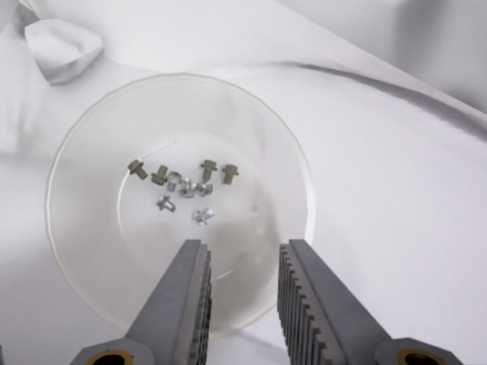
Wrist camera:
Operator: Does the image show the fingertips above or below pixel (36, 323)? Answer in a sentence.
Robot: The fingertips appear above pixel (36, 323) in the image.
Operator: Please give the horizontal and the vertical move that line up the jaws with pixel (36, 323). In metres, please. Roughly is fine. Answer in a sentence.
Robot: In its own frame, the gripper should go toward pixel (36, 323) by 0.09m left and 0.04m down.
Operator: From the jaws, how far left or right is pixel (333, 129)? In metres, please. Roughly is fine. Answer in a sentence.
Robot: The arm's lateral step to align the jaws with pixel (333, 129) is 0.04m right.
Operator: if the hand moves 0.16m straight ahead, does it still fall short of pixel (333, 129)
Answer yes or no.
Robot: No
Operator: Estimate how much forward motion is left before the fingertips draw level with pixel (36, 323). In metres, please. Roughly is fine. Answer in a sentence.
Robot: The gripper's remaining advance to be level with pixel (36, 323) is 0.04m.
